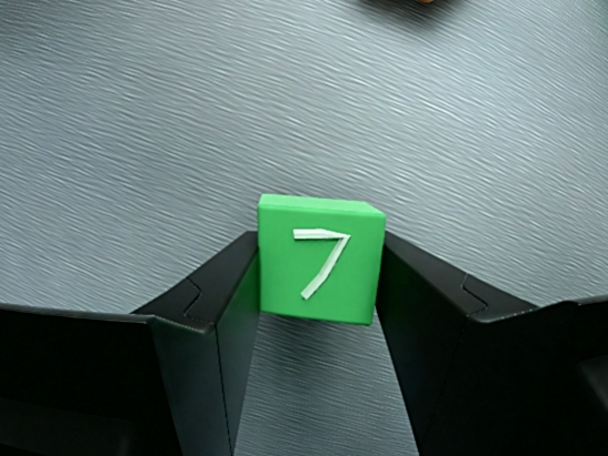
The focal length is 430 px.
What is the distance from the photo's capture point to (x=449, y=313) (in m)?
0.068

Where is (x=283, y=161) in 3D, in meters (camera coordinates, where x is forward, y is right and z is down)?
(0.139, -0.007, -0.022)

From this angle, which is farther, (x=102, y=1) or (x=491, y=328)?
(x=102, y=1)

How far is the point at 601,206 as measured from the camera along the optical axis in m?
0.150

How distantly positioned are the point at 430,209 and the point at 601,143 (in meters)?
0.084

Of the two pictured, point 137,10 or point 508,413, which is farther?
point 137,10

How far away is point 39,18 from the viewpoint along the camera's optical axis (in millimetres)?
123

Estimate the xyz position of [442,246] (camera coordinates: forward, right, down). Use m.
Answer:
(0.148, 0.050, 0.007)

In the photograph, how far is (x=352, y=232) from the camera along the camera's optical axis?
0.318 ft

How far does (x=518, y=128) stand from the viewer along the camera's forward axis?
14.2 centimetres

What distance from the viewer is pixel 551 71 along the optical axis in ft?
0.455

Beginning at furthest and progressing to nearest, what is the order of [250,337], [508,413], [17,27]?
[17,27], [250,337], [508,413]

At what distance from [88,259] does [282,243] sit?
0.086 metres

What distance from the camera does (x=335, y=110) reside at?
13.7 centimetres

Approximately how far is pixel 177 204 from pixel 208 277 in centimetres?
6.9

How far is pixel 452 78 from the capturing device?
13.7 cm
